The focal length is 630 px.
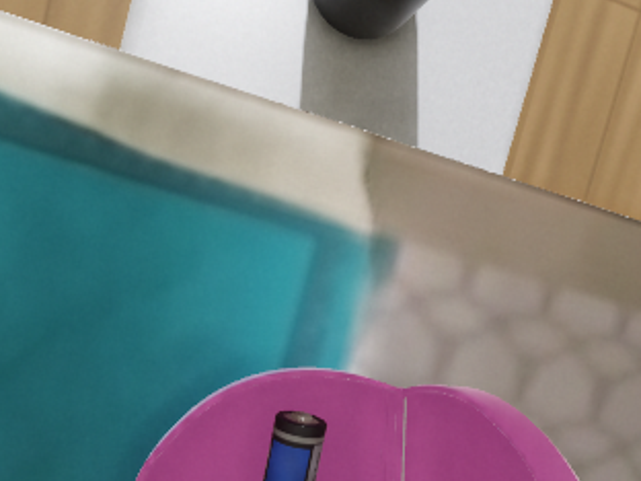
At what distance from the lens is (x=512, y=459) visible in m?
0.132

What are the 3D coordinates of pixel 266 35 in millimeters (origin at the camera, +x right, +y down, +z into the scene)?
(-61, -224, 730)

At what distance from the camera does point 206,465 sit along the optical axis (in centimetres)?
15.8

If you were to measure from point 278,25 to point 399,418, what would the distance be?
64.3 centimetres

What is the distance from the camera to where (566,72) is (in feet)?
3.587

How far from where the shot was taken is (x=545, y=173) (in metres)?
1.090

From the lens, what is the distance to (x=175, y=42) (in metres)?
0.709

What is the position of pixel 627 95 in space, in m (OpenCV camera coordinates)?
(0.529, -0.243, 1.120)

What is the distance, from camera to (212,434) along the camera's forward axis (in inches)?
6.25

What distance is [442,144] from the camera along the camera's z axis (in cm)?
77.9

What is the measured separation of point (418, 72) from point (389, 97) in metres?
0.046

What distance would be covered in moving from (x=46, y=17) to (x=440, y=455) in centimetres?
94.0

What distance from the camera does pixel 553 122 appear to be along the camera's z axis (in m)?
1.091

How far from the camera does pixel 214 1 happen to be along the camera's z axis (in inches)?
28.25

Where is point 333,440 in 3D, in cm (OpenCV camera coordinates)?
(0.4, 5.5, 16.6)
